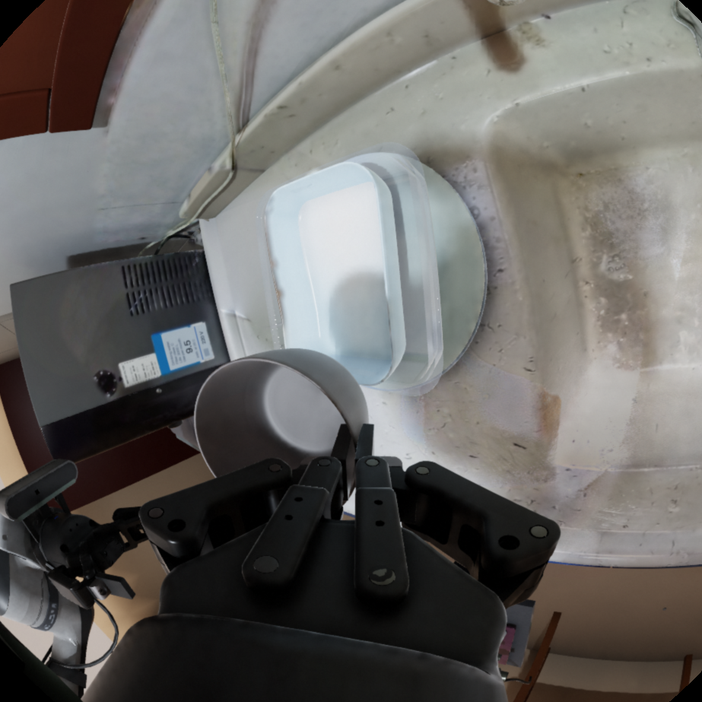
<question>The black countertop appliance at 100,322 is how far from the camera?</question>
<answer>~41.3 cm</answer>
<question>What is the true 3D distance from the thin hose at 223,71 to the pale blue rectangular container at 316,280?</question>
<answer>~23.7 cm</answer>
<question>what's the gap in depth from the thin hose at 223,71 to the pale blue rectangular container at 316,280</question>
<answer>~16.1 cm</answer>
<question>ok so pixel 222,493 and pixel 65,432, which one is further away from the camera in this shot</question>
<answer>pixel 65,432</answer>
